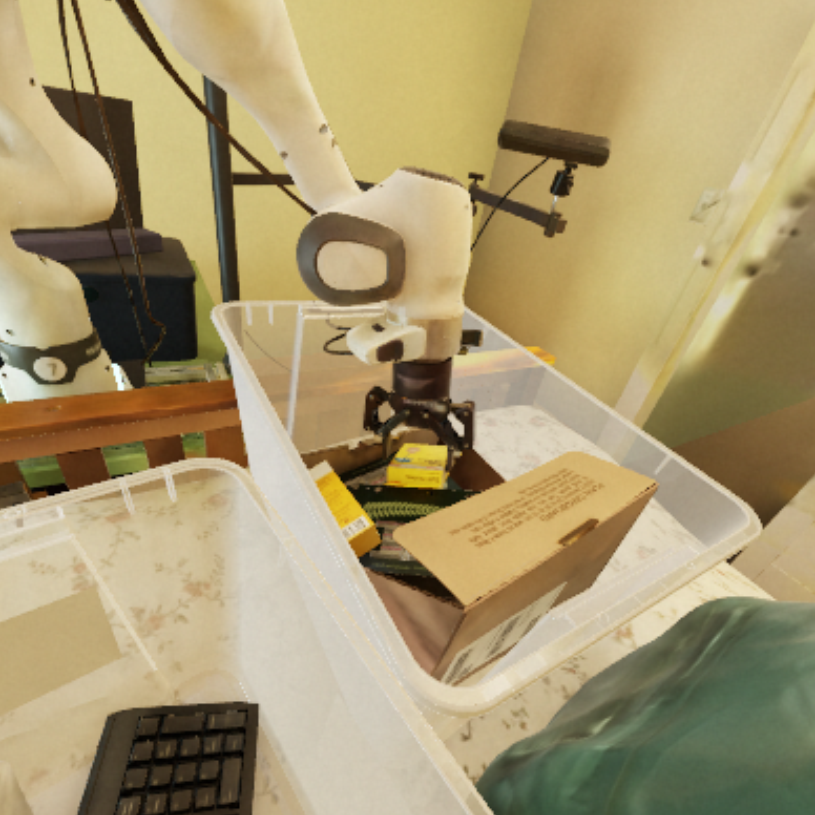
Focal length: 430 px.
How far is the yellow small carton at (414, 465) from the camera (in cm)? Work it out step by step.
True size: about 7.9 cm
Edges: (389, 464), (445, 467)
Size in the image = sqrt((445 - 389)^2 + (467 - 464)^2) = 56 px
Depth = focal length * true size / size in the image = 430 * 7.9 / 56 = 60.7 cm
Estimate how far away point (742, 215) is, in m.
1.486
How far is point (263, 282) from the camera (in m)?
2.102
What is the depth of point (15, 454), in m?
0.571
